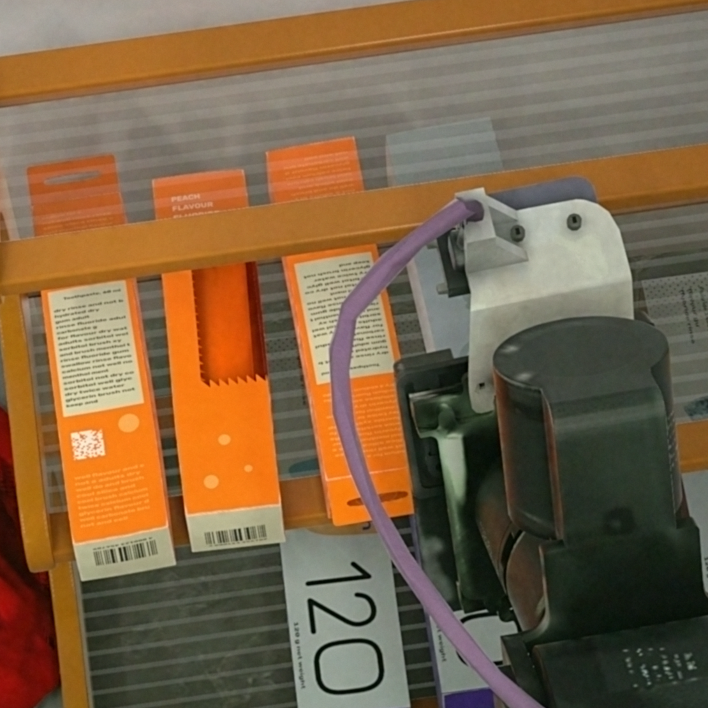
the orange box at (206, 324) distance from lens (centimeters)	126.5
pixel (465, 178) observed depth (centimeters)	116.1
nearest pick (pixel (125, 47), pixel (409, 578))	pixel (409, 578)
pixel (687, 571) distance to camera (centimeters)	99.3
